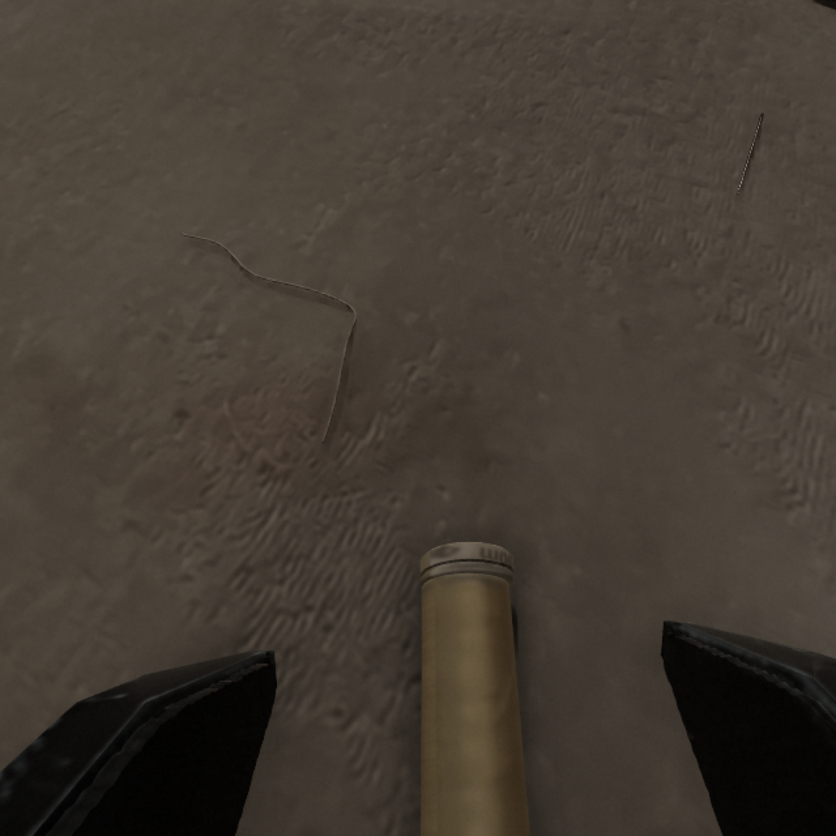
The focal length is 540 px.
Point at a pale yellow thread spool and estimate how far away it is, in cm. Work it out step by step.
Location: (461, 696)
Endpoints: (422, 689), (518, 688)
Apparent size = √((518 - 422)² + (689 - 688)²) = 96 px
True size ≈ 1.6 cm
Distance = focal length · true size / apparent size = 540 · 1.6 / 96 = 9.0 cm
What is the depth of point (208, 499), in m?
0.121
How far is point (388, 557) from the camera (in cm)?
11.6
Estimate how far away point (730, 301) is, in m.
0.141
